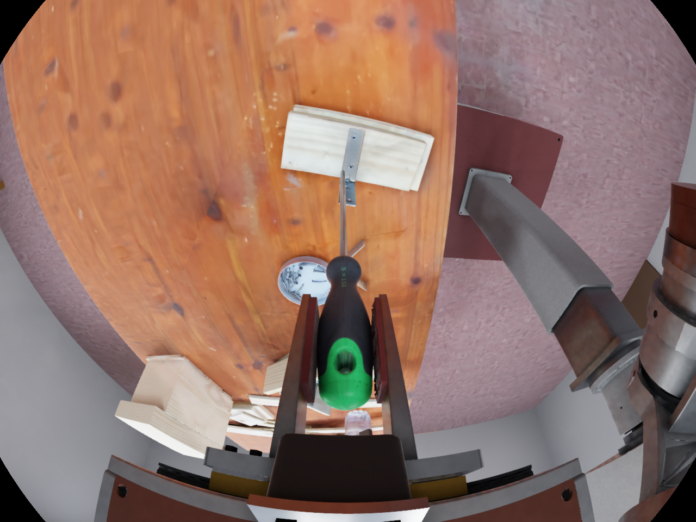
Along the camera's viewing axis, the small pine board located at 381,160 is 293 mm out.
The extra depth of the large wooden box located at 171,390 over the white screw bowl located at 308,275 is 86 mm.
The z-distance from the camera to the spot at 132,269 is 428 mm.
